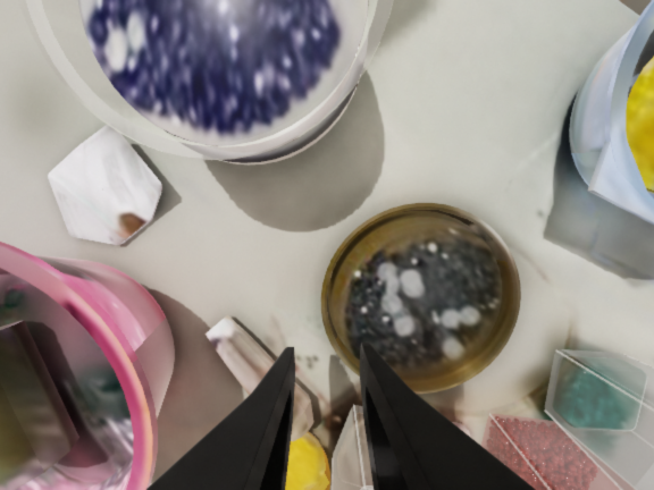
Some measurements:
The small white block at column 91, row 201 and the gold disc at column 403, row 298 sit about 18.0cm from each other.
From where the picture was taken, the gold disc at column 403, row 298 is about 16.5cm away.
The small white block at column 91, row 201 has a depth from the camera of 15.5cm.
Between the surface at column 271, row 117 and the surface at column 492, row 286, the nearer to the camera turns out to be the surface at column 271, row 117.
The surface at column 99, row 285 appears at a camera distance of 13.1cm.
